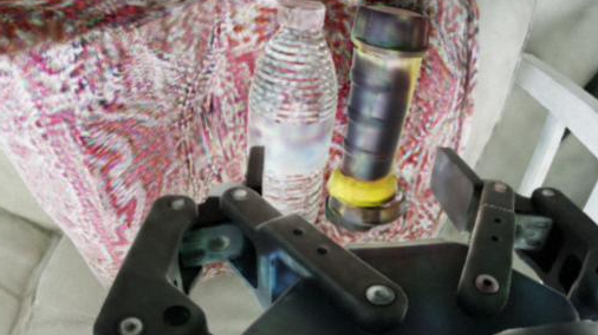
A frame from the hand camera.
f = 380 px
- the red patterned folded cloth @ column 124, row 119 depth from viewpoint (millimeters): 220
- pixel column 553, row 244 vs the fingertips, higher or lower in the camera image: lower
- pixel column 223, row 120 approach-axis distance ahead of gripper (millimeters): 132
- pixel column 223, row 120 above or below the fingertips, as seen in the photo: above
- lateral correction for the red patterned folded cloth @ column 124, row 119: left
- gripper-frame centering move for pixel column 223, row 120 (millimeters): left: 76 / down: 30
